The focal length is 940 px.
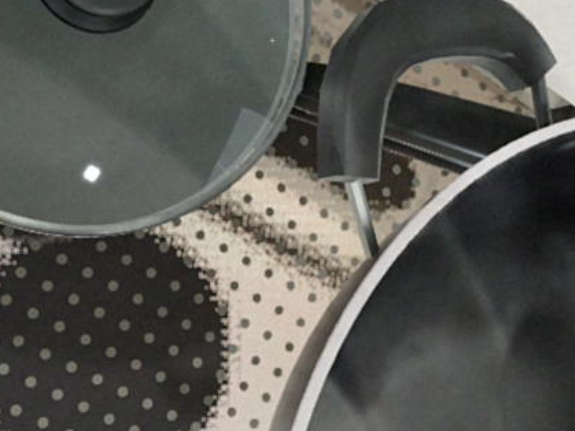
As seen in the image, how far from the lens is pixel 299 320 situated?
52.0 cm

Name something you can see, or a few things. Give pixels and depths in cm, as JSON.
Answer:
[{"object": "glass pot lid", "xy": [78, 63], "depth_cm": 39.0}]

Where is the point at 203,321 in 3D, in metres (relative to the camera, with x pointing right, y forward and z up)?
(-0.044, 0.497, -0.056)

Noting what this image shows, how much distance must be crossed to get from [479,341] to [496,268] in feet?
0.07

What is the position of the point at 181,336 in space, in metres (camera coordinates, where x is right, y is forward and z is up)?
(-0.056, 0.491, -0.064)

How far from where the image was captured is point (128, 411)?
47.8 cm

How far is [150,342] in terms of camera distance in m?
0.48

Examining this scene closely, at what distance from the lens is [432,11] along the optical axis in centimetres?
21.3

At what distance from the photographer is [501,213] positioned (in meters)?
0.28

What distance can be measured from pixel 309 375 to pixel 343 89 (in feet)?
0.20

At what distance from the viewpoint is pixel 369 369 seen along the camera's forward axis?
0.27m

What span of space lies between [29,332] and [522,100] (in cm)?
32.8

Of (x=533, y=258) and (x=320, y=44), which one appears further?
(x=320, y=44)

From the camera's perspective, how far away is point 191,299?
0.49 metres

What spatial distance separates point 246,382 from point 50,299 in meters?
0.12

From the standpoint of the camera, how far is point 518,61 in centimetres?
22.5

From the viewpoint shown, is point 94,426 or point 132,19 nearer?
point 132,19

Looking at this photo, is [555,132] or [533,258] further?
[533,258]
